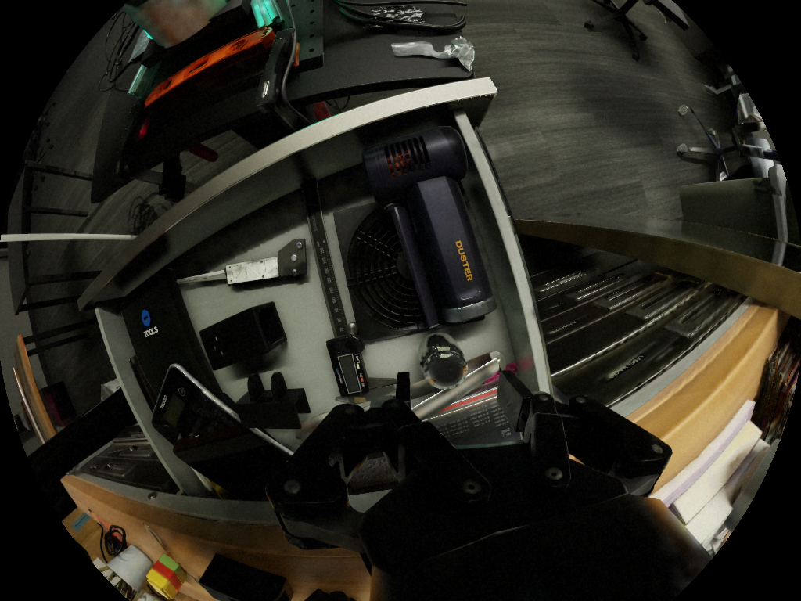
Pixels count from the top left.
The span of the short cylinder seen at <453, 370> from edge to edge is 38 millimetres.
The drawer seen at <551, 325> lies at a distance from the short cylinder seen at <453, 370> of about 304 millimetres.
